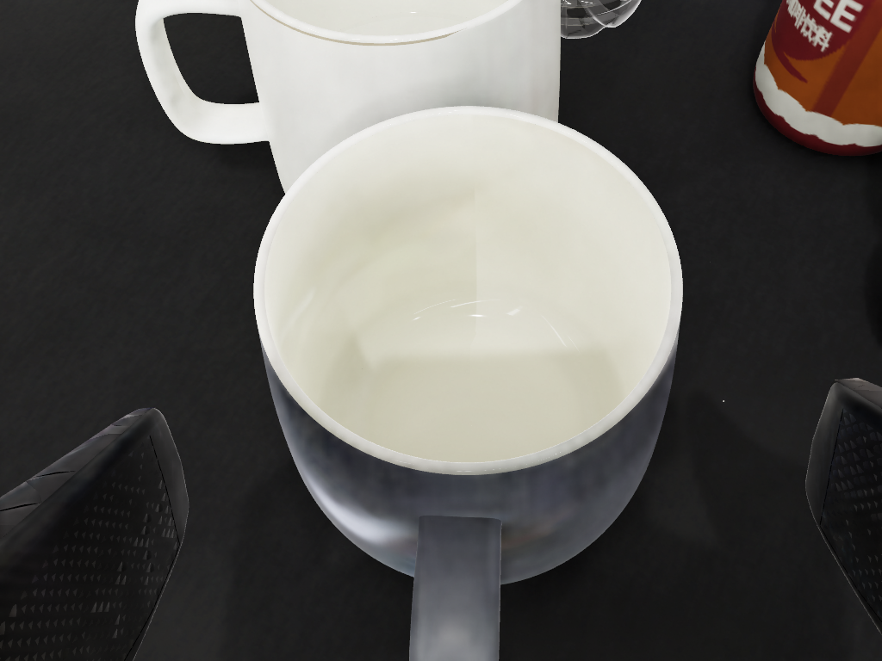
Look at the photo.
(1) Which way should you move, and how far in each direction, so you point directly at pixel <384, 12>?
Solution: 31 mm to the left and 54 mm up should do it.
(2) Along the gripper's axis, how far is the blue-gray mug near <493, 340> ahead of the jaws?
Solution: About 102 mm.
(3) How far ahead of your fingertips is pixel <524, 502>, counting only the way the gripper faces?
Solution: Approx. 6 mm.
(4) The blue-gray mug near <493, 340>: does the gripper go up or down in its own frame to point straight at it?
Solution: In the tool frame, the vertical direction toward the blue-gray mug near <493, 340> is down.
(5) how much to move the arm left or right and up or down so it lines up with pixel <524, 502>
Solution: 6 mm to the right and 16 mm down to line up with pixel <524, 502>.
